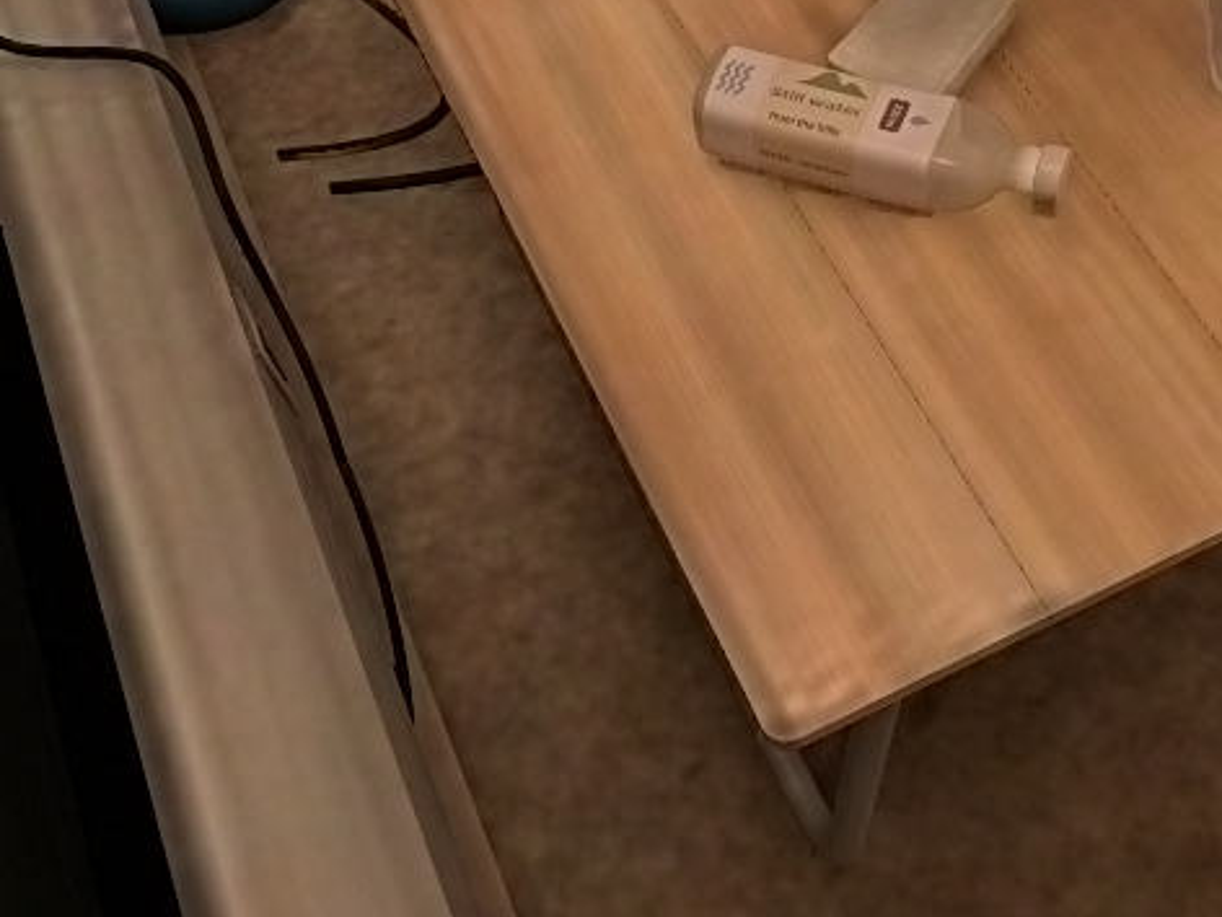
> Give the true size of the white bottle at (793, 125) along its longest axis. I need it in centimeters. Reply in plain English.
End to end, the white bottle at (793, 125) spans about 19.4 centimeters.
> Is the white bottle at (793, 125) more than 13 centimeters in width? Reply YES or NO.
NO
> How far is the white bottle at (793, 125) from me, looking through this camera in centimeters? Reply in plain English.
Measured from the camera, the white bottle at (793, 125) is 87.8 centimeters away.
